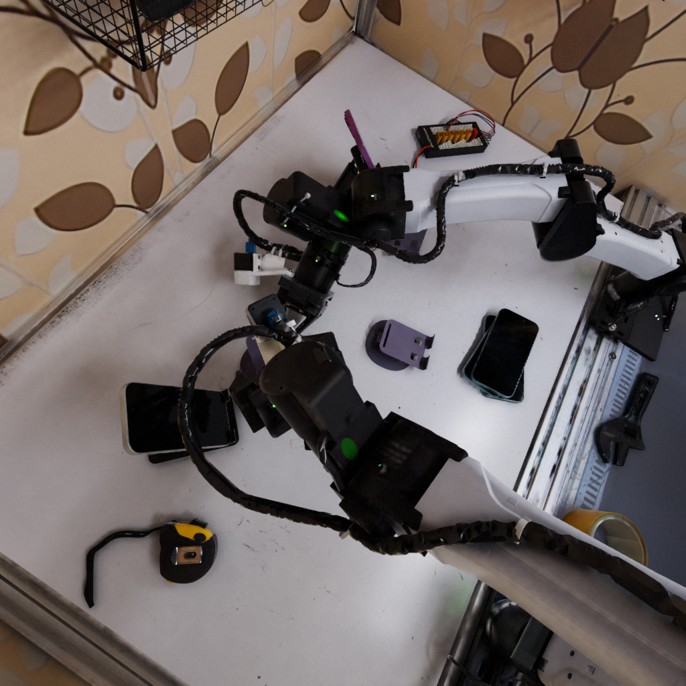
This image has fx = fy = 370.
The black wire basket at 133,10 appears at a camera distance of 243 millimeters.
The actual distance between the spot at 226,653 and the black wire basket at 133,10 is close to 612 millimeters.
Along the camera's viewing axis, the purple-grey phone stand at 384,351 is 566 millimeters out.
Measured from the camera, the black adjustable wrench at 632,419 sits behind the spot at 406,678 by 161 millimeters.
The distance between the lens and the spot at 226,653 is 437 millimeters.
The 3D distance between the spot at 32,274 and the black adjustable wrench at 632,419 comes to 931 millimeters.
